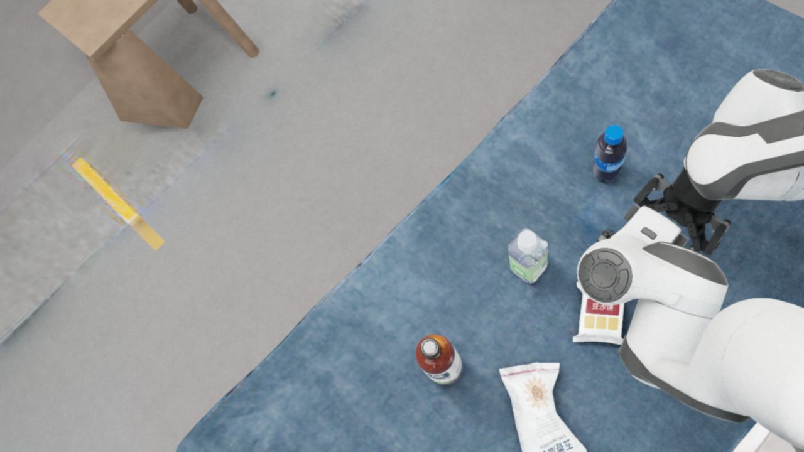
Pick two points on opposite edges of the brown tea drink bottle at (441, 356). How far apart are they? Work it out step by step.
True span ≈ 6.4 cm
Edge pixels: (425, 372), (453, 346)
Span in the image = √((453 − 425)² + (372 − 346)²) = 38 px
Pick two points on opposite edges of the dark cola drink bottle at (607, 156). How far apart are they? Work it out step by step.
True span ≈ 5.5 cm
Edge pixels: (594, 154), (624, 160)
Span in the image = √((624 − 594)² + (160 − 154)²) = 31 px
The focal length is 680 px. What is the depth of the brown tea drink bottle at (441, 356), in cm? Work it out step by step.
Distance from the camera = focal length × true span / span in the image = 680 × 6.4 / 38 = 114.5 cm
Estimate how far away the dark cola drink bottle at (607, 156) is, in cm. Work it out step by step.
Distance from the camera = focal length × true span / span in the image = 680 × 5.5 / 31 = 120.6 cm
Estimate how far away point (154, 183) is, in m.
2.44
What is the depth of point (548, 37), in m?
2.35
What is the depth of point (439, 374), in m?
1.13
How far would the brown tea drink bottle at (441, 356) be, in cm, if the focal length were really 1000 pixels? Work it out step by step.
Distance from the camera = focal length × true span / span in the image = 1000 × 6.4 / 38 = 168.4 cm
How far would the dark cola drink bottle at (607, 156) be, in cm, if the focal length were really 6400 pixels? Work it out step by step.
Distance from the camera = focal length × true span / span in the image = 6400 × 5.5 / 31 = 1135.5 cm
